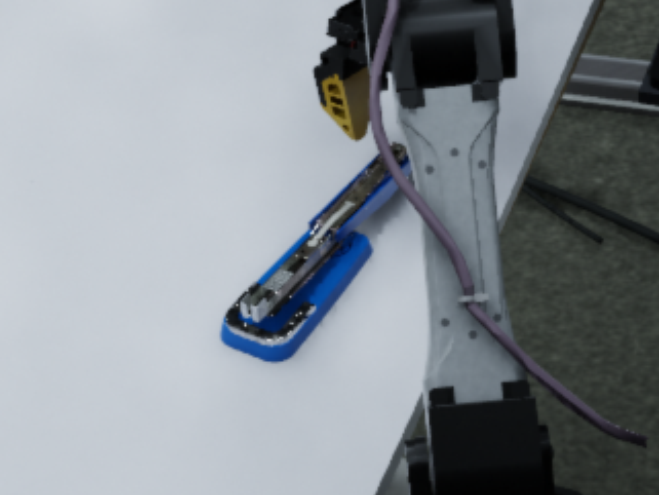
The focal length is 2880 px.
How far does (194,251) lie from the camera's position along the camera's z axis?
2.118m

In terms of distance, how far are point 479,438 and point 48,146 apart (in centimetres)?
58.5

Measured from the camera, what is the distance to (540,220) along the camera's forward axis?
307.7cm

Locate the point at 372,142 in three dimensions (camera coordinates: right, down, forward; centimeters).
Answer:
(3.3, -7.9, 219.3)

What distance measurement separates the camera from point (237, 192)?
216.3cm

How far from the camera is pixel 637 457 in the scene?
2.816 meters

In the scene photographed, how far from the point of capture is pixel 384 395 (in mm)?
1995

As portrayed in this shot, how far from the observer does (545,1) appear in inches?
90.56

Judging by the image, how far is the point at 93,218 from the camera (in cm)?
215.3

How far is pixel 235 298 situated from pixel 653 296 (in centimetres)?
98.6

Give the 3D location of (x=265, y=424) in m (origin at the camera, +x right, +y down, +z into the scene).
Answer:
(-0.044, 0.121, 1.983)

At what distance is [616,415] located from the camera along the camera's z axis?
2.859 metres

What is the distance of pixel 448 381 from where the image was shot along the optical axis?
5.790 ft

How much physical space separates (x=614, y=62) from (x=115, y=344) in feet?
4.162

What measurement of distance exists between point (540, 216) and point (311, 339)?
1.073 m

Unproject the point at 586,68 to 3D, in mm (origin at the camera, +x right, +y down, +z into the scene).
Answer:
(283, -197, 3196)
